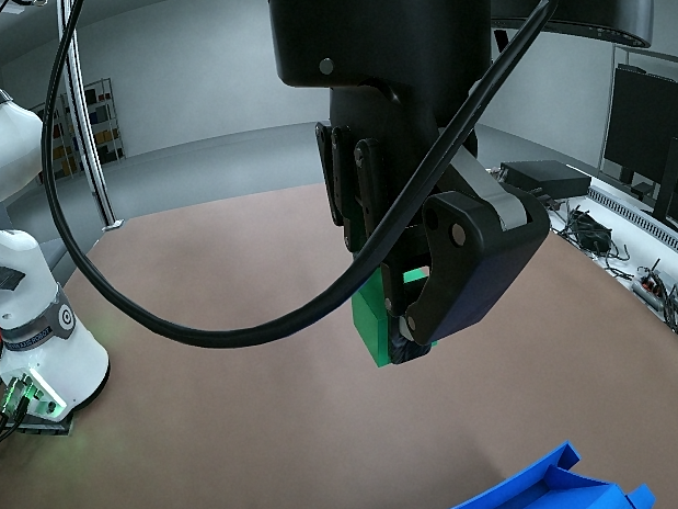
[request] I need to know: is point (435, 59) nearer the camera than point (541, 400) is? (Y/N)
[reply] Y
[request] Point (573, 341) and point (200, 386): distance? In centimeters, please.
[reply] 55 centimeters
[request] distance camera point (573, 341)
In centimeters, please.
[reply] 41 centimeters
